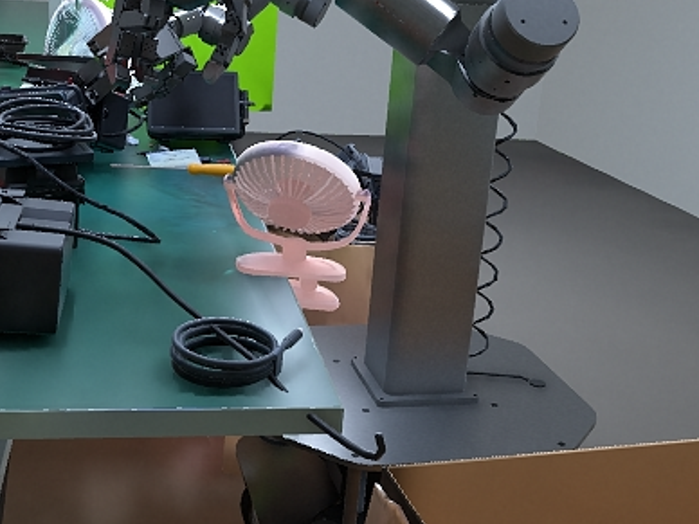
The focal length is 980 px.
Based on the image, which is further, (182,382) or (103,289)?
(103,289)

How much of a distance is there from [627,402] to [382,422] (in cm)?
132.8

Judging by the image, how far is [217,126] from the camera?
171.9 cm

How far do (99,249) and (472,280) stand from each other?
2.067 feet

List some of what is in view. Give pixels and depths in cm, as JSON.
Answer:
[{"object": "pink clip fan", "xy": [317, 193], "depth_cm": 110.5}]

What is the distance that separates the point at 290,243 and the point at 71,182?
270 mm

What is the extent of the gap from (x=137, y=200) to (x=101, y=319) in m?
0.456

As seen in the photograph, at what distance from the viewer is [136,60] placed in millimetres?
1239

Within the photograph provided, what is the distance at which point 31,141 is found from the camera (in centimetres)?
115.4

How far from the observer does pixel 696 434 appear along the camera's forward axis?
2.522 m

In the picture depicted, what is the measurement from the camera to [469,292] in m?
1.575

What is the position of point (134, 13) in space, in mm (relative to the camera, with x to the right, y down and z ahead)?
(-257, -297, 1151)

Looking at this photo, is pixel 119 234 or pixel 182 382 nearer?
pixel 182 382

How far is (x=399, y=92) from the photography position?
1518mm

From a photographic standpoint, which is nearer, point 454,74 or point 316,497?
point 454,74

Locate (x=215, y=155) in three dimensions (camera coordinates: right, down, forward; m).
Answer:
(-0.239, -0.189, 1.731)

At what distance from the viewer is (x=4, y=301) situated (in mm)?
888

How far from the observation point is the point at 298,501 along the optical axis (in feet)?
5.342
